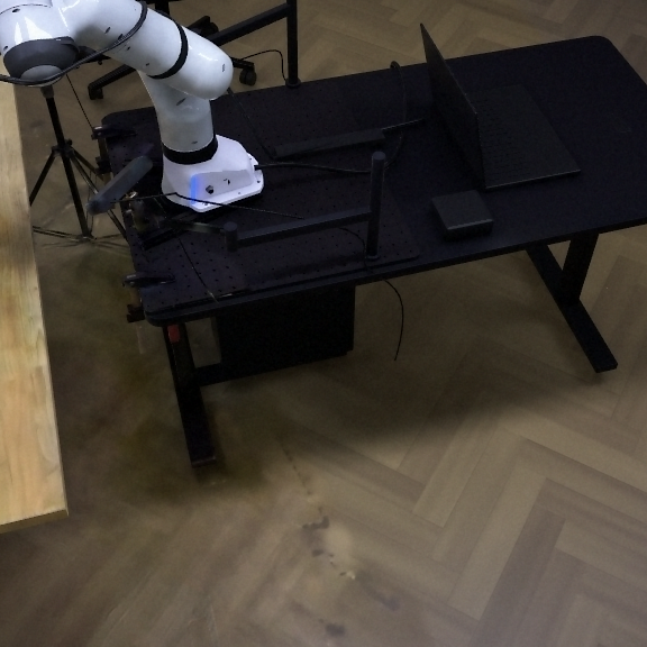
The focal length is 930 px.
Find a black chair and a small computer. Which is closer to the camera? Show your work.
Black chair: at (120, 73), depth ~ 345.5 cm
Small computer: at (448, 208), depth ~ 206.4 cm
Compare the depths: 206.4 < 345.5
Closer: small computer
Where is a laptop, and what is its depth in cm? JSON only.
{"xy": [498, 129], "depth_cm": 228.7}
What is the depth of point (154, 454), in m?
2.536
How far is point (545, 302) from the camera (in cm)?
294.3
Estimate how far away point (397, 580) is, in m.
2.331
